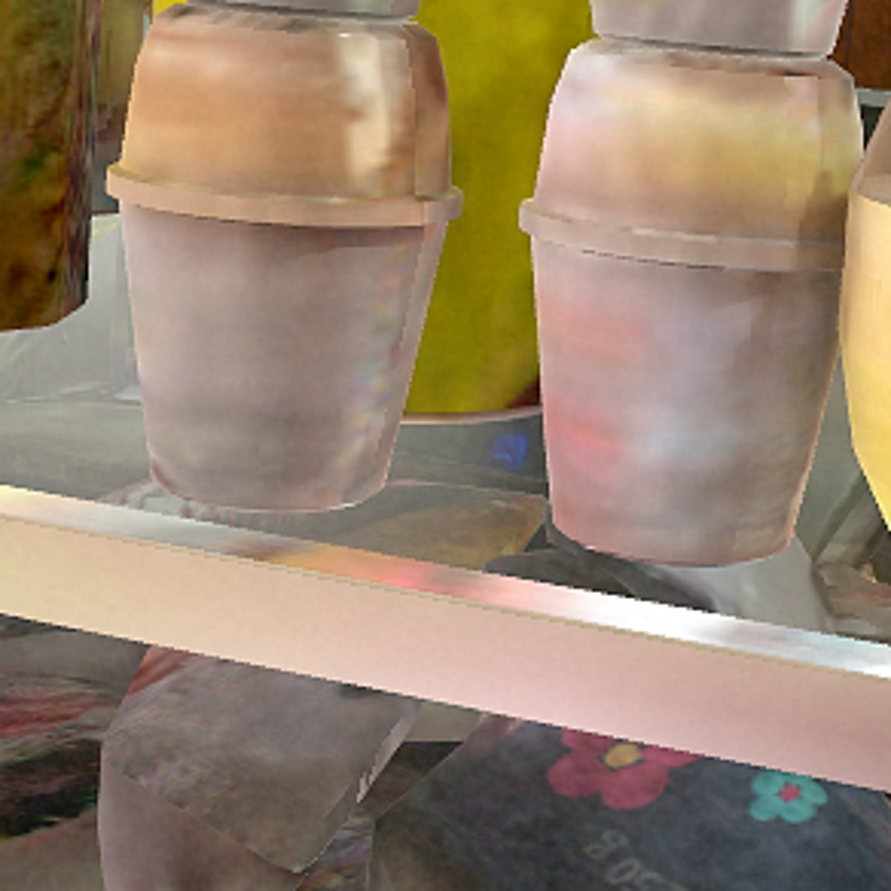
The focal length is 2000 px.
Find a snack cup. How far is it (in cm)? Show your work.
Location: (718, 190)
Edge pixels: (644, 564), (706, 55)
Size in the image = √((706 - 644)² + (564 - 55)²) = 513 px
Actual size ≈ 11.0 cm
Distance = focal length × actual size / size in the image = 2000 × 11.0 / 513 = 42.9 cm
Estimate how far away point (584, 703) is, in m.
0.387
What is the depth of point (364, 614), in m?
0.399
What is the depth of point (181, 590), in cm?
41.1
